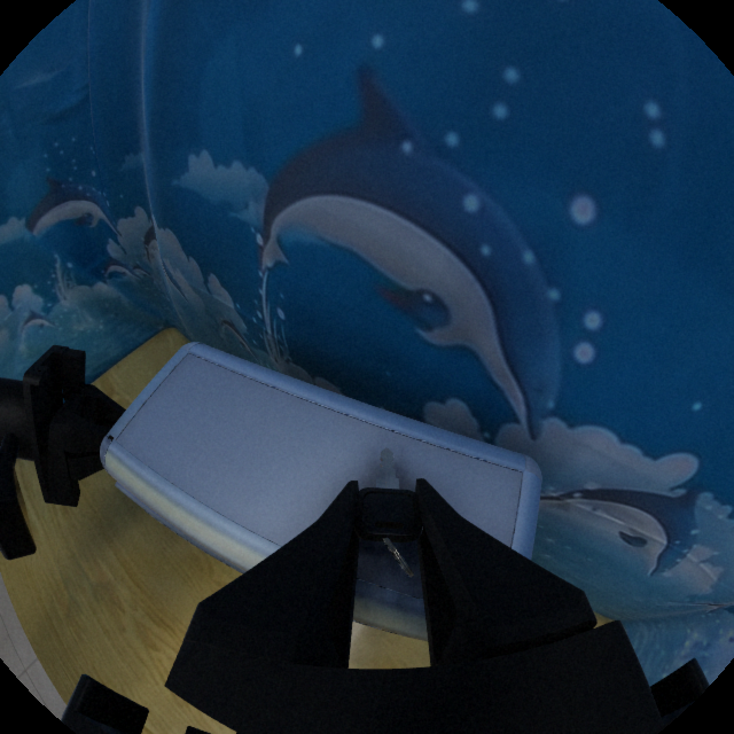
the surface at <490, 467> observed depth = 13.2cm
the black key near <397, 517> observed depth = 9.2cm
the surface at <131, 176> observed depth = 27.9cm
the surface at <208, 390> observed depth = 15.0cm
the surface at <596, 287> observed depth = 9.0cm
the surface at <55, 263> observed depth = 33.3cm
